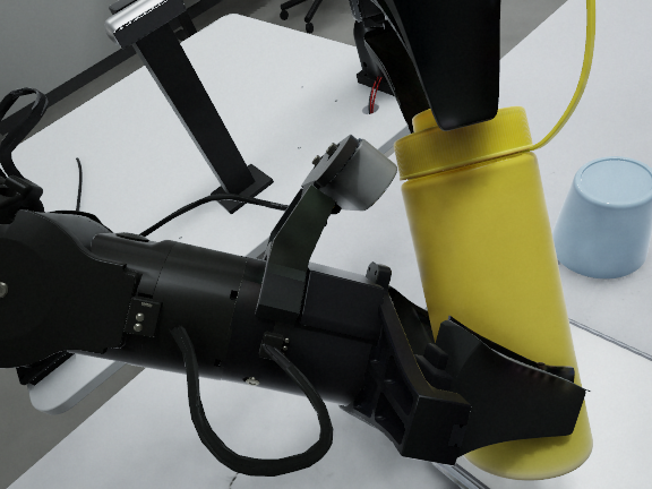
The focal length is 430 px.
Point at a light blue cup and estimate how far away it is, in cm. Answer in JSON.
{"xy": [616, 198], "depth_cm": 32.1}
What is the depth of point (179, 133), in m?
0.759
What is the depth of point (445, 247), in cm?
19.0
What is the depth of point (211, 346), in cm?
17.1
